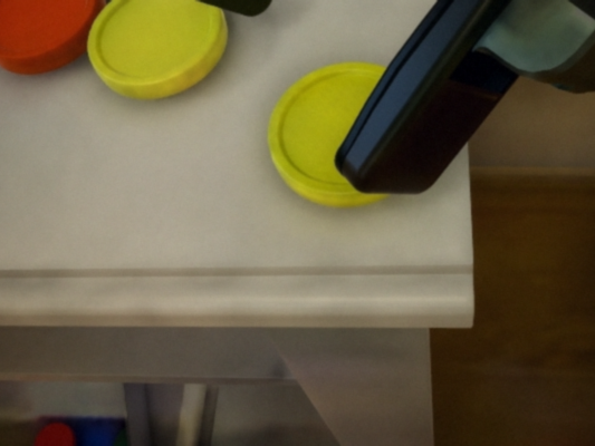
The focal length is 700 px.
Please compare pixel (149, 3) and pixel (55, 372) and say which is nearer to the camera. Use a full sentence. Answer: In the comparison between pixel (149, 3) and pixel (55, 372), the closer to the camera is pixel (149, 3).
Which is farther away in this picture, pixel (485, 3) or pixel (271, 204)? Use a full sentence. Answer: Seen from the camera, of pixel (485, 3) and pixel (271, 204) the further one is pixel (271, 204).
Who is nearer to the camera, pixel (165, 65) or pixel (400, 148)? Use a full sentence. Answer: Of pixel (165, 65) and pixel (400, 148), the camera is closer to pixel (400, 148).
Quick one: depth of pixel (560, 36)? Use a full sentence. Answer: From the look of it, pixel (560, 36) is 3.3 in from the camera.
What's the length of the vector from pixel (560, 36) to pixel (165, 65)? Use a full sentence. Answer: Measured in 3D, the distance from pixel (560, 36) to pixel (165, 65) is 3.9 in.
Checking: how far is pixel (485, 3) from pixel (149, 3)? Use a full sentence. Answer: The direct distance between pixel (485, 3) and pixel (149, 3) works out to 4.2 in.
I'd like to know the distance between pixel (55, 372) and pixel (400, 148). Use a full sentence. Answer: Pixel (55, 372) and pixel (400, 148) are 13.9 in apart.
